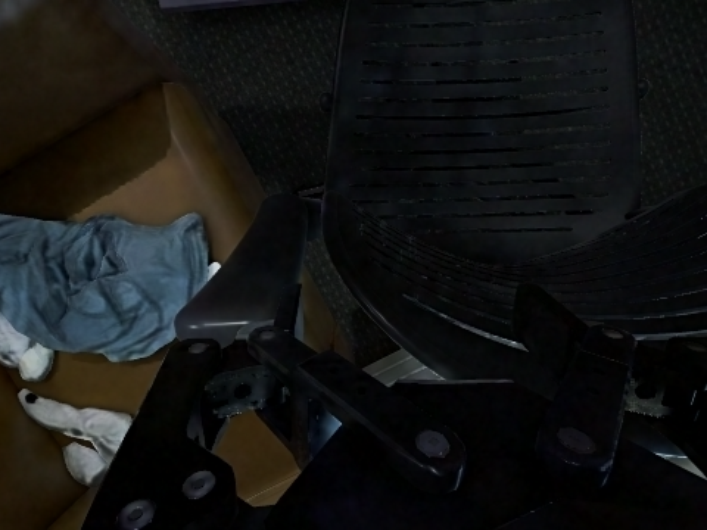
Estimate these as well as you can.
sensor-to-blue-grey cloth at (69, 281) distance = 570 mm
point (230, 399) depth value = 106 mm
viewer distance to the black chair at (385, 280) = 248 mm
camera-nearest of point (345, 295) and point (221, 224) = point (221, 224)
point (511, 142) rearward offset from point (348, 368) = 543 mm
viewer distance to point (620, 493) = 69 mm
point (376, 395) camera distance = 81 mm
